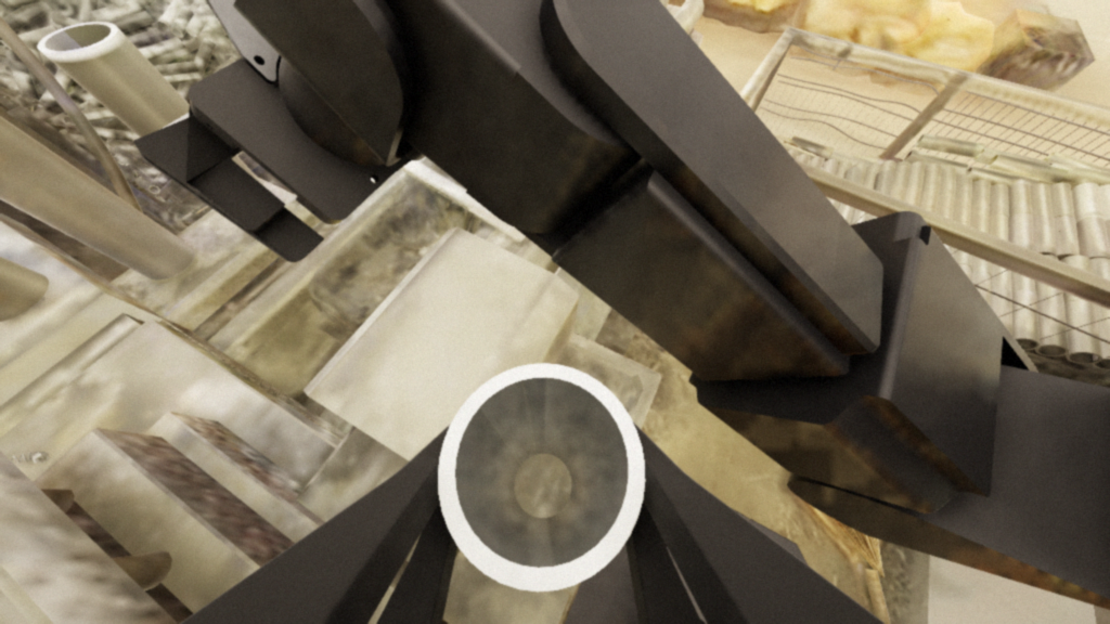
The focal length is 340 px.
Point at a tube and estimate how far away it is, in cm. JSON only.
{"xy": [570, 419], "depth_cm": 11.5}
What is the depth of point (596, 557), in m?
0.065
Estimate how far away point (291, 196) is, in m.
0.386
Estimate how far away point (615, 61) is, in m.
0.082
